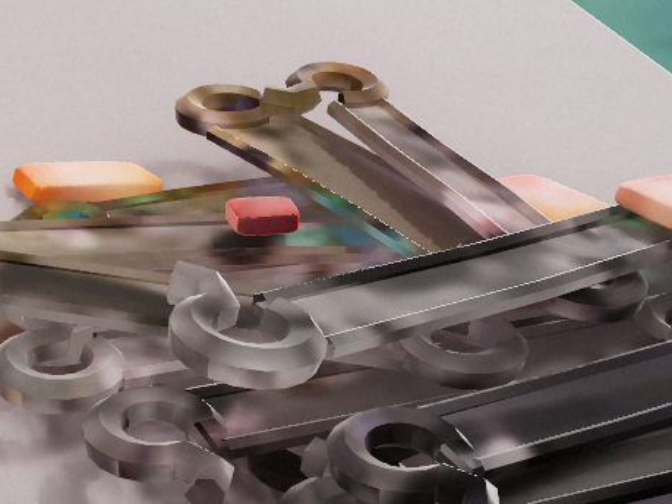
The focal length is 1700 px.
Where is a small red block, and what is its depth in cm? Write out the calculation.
Position in the image: (270, 214)
Opposite edges: (225, 216), (299, 216)
Size in the image = 299 - 225 = 74 px
True size ≈ 1.3 cm
Distance = focal length · true size / size in the image = 1700 · 1.3 / 74 = 29.9 cm
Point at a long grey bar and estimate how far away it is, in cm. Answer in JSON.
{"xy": [338, 301], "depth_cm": 23.1}
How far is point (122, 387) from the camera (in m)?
0.255
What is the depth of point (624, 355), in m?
0.257
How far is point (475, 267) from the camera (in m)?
0.250
